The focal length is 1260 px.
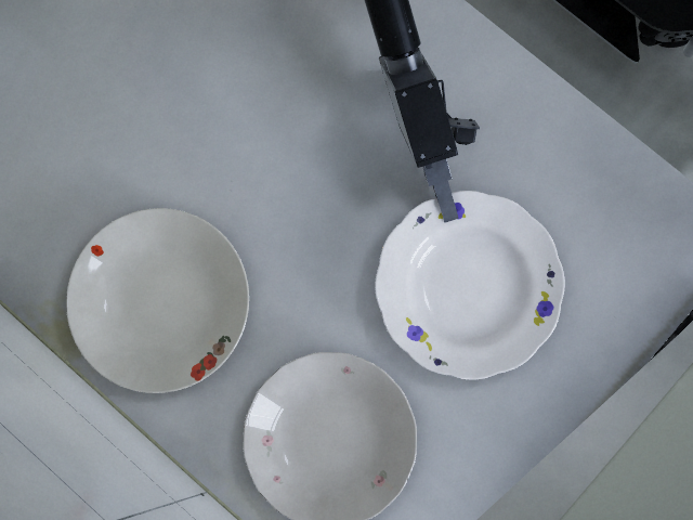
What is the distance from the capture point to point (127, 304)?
4.637 feet

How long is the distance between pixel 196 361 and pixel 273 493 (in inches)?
6.58

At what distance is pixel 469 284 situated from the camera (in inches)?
54.24

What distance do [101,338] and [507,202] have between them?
18.55 inches

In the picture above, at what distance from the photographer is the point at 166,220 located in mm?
1400

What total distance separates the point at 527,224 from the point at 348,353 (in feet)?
0.78

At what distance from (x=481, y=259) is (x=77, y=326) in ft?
1.48

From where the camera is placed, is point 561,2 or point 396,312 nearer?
point 396,312

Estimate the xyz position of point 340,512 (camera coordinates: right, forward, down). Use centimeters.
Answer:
(-0.6, 134.9, 27.0)

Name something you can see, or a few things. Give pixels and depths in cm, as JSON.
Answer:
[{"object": "white scalloped plate", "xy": [442, 295], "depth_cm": 137.7}]

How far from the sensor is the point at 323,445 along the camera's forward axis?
1.38m

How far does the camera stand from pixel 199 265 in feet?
4.63

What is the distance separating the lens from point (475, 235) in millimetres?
1380

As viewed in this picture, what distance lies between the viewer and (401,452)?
1353mm

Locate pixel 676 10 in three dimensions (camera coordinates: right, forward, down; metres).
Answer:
(0.497, 1.900, -0.376)

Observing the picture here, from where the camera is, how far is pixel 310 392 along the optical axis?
1383mm
